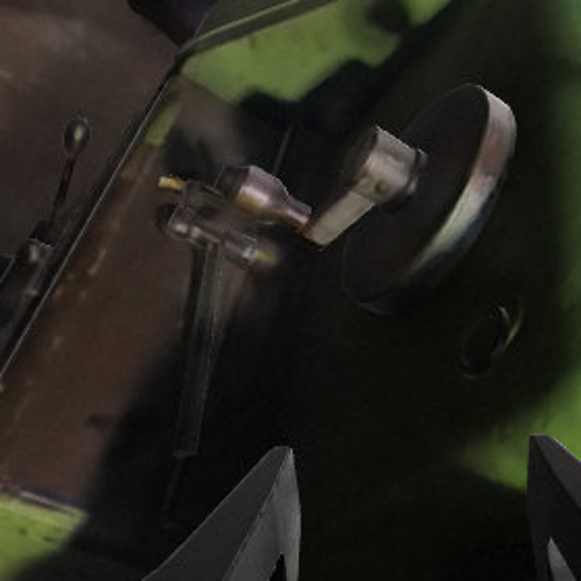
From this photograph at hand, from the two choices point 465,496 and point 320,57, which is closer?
point 465,496

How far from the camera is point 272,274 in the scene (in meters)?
0.687

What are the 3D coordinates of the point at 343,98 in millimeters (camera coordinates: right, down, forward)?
(59, -209, 784)

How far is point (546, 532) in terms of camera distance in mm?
96

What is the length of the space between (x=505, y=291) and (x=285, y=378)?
28.2 cm

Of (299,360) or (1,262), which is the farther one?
(1,262)

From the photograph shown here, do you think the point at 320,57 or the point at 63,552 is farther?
the point at 320,57

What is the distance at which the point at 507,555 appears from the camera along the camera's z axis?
343mm

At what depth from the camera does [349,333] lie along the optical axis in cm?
54.9

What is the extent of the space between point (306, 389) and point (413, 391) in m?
0.164

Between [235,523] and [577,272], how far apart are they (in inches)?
11.43

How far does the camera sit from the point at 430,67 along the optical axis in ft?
2.212

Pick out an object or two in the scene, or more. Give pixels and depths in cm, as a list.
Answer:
- metal disc (370,181): 48.6 cm
- feed levers (235,241): 67.0 cm

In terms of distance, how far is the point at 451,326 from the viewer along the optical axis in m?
0.417

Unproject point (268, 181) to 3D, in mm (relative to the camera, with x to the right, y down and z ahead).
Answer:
(-13, -80, 537)

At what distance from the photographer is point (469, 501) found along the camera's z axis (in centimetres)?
35.0

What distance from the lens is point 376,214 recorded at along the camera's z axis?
1.787 ft

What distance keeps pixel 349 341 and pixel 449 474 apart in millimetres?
192
